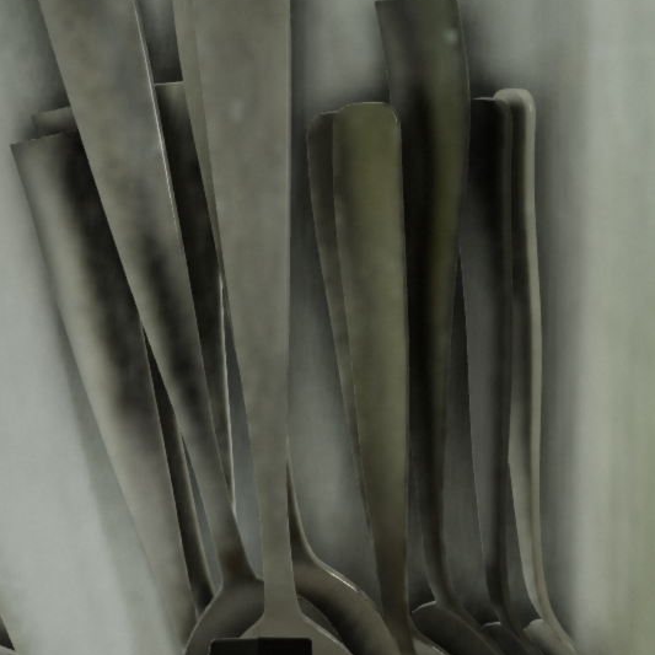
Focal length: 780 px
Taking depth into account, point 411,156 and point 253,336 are 4 centimetres apart.
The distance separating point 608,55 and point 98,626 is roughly 14 centimetres.
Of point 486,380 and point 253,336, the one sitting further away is point 486,380.
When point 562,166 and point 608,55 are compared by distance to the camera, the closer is point 608,55.
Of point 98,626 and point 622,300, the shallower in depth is point 622,300.
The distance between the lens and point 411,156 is 14 centimetres.
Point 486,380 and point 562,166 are 4 centimetres apart.
